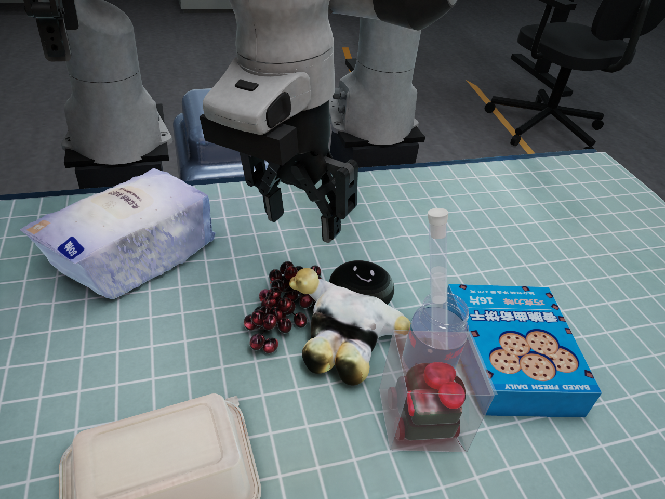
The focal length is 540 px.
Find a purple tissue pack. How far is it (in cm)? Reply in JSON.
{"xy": [135, 223], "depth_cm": 66.3}
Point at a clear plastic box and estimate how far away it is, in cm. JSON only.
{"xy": [452, 387], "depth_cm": 51.2}
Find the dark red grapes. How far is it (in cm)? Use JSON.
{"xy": [273, 301], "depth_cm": 67.6}
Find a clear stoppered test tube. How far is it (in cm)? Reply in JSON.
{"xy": [435, 259], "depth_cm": 56.9}
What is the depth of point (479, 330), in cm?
64.1
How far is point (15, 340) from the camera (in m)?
0.636
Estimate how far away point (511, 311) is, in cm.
67.0
